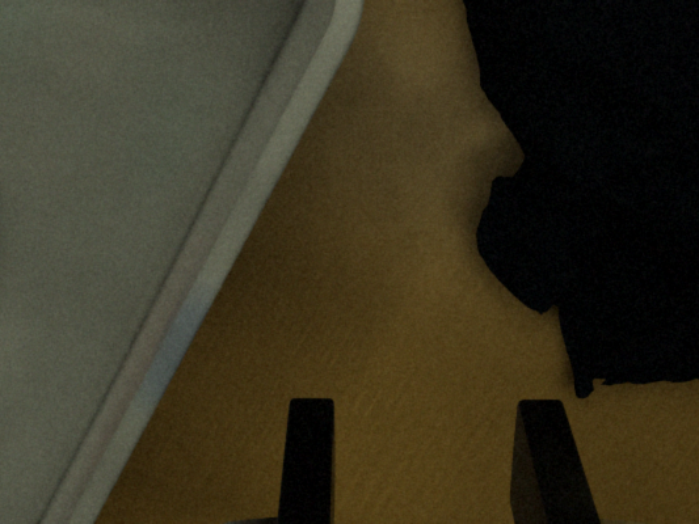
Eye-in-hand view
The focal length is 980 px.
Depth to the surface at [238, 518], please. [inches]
18 inches.
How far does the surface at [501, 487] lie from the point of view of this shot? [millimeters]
446 millimeters.
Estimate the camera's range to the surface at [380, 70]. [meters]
0.38 meters.
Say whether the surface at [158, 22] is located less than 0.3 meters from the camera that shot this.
No.
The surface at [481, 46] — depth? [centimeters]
36 centimeters.
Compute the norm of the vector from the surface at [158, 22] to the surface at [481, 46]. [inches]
5 inches.
